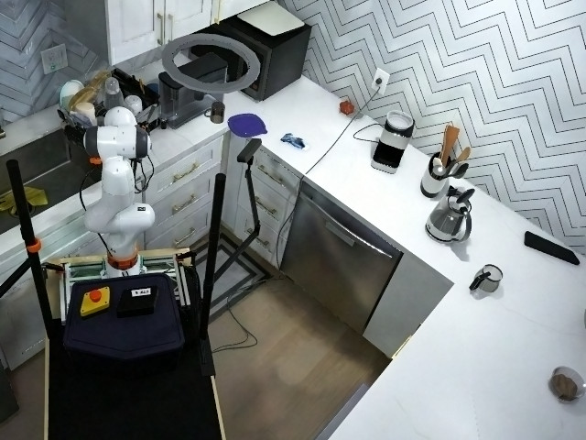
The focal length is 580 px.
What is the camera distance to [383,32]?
2.892m

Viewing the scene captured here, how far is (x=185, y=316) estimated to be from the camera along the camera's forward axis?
2.396m

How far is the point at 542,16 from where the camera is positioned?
2.366 m

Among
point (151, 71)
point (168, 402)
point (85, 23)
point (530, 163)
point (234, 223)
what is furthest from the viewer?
point (234, 223)

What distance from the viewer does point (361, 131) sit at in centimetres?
313.3

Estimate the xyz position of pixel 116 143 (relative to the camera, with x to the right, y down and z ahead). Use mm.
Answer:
(-590, -256, 1953)

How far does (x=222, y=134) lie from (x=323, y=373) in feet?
4.587

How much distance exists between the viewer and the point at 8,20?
240.2cm

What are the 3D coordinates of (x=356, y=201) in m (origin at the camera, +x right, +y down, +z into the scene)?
(0.303, -0.089, 2.773)

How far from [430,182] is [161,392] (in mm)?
1552

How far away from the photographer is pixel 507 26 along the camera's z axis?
2.478 metres

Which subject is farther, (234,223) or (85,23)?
(234,223)

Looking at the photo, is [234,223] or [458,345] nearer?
[458,345]

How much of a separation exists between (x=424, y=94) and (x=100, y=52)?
5.082 feet

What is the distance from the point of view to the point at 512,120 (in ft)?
8.790

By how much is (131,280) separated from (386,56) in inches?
66.13

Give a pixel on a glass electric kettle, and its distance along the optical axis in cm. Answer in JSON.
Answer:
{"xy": [452, 203], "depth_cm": 269.4}

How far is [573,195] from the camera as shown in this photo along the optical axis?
2.668 m

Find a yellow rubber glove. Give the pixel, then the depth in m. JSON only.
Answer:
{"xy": [30, 192], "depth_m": 2.748}
